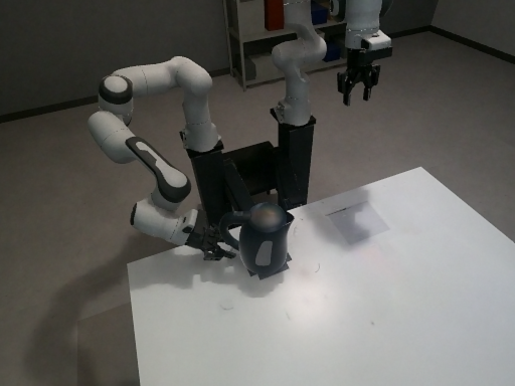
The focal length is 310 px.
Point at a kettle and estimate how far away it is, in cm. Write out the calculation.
Pixel: (266, 229)
Edge pixels: (219, 229), (287, 243)
Apparent span = √((287 − 219)² + (243 − 229)²) = 69 px
Physical span ≈ 21.1 cm
Depth = focal length × physical span / apparent span = 310 × 21.1 / 69 = 94.8 cm
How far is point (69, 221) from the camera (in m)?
2.223
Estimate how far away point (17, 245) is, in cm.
208.9
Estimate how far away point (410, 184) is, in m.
1.264
